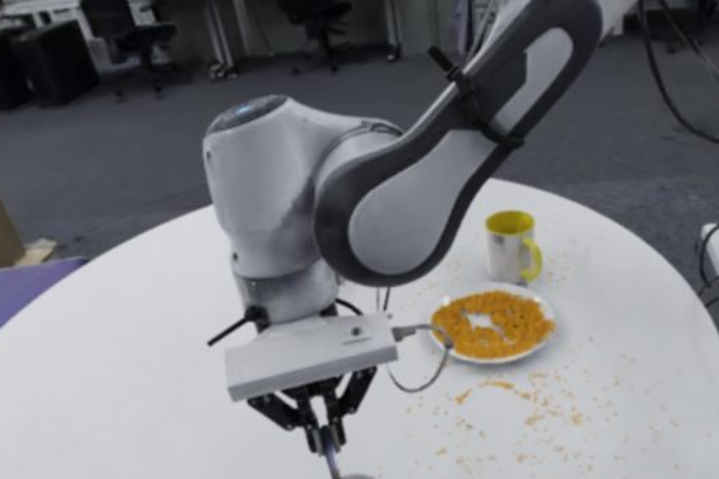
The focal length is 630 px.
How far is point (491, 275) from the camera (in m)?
1.077
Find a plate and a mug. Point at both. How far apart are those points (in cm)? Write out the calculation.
Plate: at (544, 305), depth ≈ 97.6 cm
Mug: at (514, 242), depth ≈ 101.9 cm
Difference across the image ≈ 10.4 cm
Depth difference = 101.9 − 97.6 = 4.3 cm
Total distance = √(difference across the image² + depth difference²) = √(10.4² + 4.3²) = 11.3 cm
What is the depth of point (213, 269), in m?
1.218
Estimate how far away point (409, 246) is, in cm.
42.6
